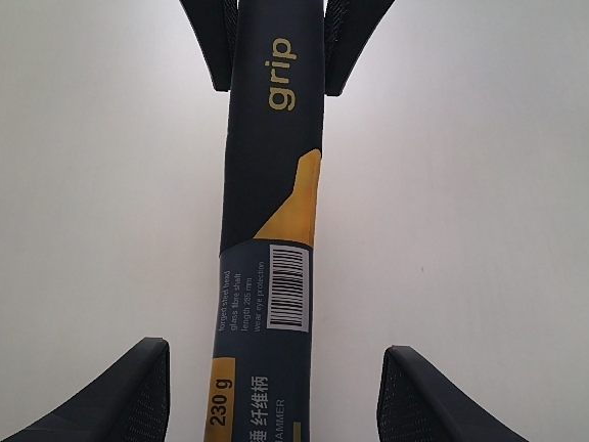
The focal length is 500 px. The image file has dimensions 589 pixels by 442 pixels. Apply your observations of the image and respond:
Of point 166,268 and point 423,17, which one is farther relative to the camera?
point 423,17

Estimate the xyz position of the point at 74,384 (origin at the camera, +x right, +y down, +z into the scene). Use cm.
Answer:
(-9.5, 7.0, 21.1)

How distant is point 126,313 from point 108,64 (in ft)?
0.493

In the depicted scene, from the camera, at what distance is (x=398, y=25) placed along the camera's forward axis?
31.9 centimetres

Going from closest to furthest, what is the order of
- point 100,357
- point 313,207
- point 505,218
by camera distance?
point 313,207
point 100,357
point 505,218

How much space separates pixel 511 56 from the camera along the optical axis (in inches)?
12.38

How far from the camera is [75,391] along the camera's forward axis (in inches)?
8.26

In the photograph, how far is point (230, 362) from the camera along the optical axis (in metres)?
0.116

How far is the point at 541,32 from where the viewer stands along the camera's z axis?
0.326 meters

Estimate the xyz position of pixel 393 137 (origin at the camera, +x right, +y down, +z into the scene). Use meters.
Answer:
(0.055, -0.046, 0.281)

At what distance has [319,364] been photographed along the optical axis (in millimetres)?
223

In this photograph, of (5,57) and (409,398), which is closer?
(409,398)

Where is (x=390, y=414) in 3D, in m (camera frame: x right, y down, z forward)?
(0.022, 0.044, 0.114)

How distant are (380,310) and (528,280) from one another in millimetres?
76

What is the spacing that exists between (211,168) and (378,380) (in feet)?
0.439

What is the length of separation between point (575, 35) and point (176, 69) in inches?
9.98

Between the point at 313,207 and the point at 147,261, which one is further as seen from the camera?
the point at 147,261

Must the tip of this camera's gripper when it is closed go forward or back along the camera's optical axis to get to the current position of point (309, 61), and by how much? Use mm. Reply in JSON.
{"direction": "forward", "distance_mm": 35}

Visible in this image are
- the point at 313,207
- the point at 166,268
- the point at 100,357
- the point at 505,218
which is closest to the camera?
the point at 313,207

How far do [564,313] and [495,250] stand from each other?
0.139ft

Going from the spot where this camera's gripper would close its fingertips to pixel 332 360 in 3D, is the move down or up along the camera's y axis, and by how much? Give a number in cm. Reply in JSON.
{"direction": "down", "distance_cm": 2.5}

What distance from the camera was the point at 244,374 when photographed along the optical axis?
11.4 cm

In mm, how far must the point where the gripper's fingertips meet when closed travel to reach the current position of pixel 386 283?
130

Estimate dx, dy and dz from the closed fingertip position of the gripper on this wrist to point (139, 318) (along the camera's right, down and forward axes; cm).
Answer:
(-6.6, 0.7, 10.4)

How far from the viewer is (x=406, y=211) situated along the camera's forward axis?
26.1 centimetres

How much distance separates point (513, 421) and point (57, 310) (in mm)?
208

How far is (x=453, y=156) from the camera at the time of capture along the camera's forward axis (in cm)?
27.8
